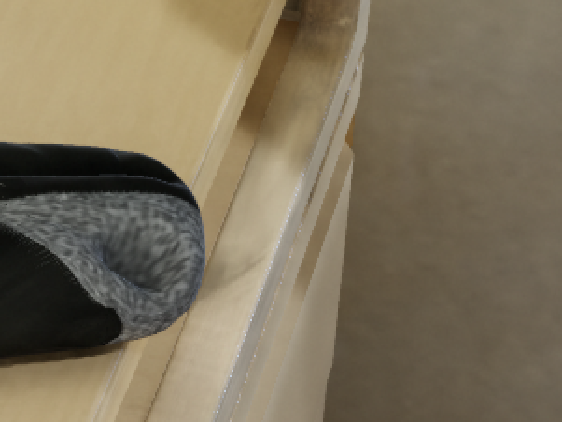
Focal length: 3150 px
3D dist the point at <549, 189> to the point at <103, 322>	1.4 feet
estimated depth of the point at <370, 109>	4.0 feet
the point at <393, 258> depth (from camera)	4.1 feet
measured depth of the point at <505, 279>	4.1 feet
